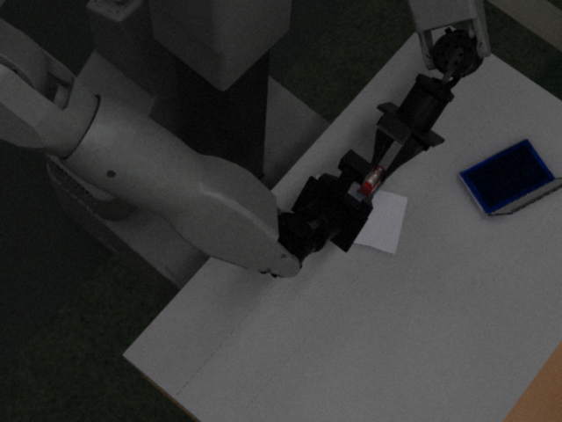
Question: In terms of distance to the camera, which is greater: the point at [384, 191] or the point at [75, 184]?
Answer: I think the point at [75, 184].

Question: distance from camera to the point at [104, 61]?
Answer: 196 centimeters or so.

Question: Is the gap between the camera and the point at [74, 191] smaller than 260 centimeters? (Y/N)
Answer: Y

